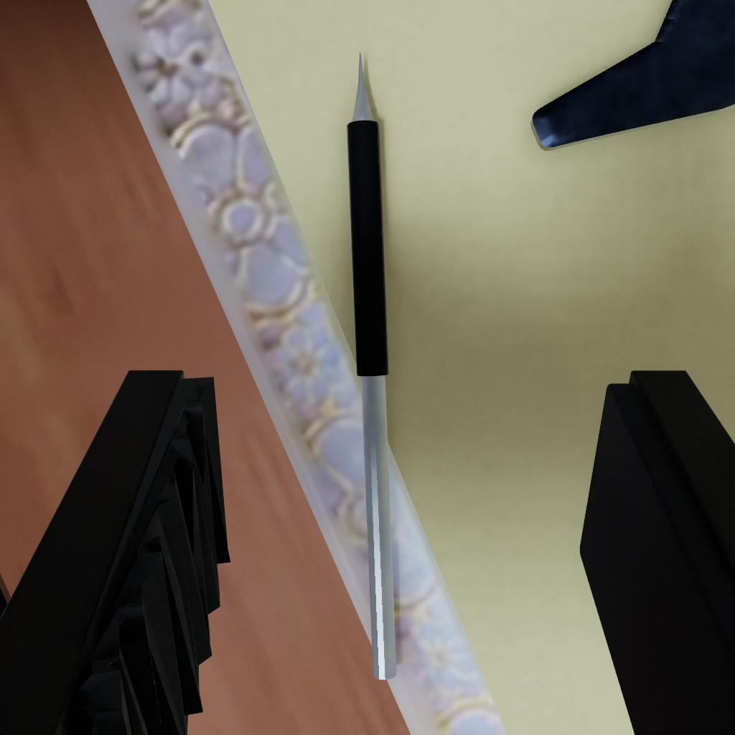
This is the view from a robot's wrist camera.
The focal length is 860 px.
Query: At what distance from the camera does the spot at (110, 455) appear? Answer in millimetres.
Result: 87 millimetres, roughly.
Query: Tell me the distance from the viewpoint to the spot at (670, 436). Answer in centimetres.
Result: Depth: 9.0 centimetres.
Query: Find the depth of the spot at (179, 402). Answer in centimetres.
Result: Somewhere near 9.5 centimetres.
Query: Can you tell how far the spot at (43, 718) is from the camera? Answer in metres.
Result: Roughly 0.061 metres.
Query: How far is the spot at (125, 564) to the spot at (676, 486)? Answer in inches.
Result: ~2.1 inches
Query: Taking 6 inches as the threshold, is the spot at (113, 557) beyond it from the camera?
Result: No
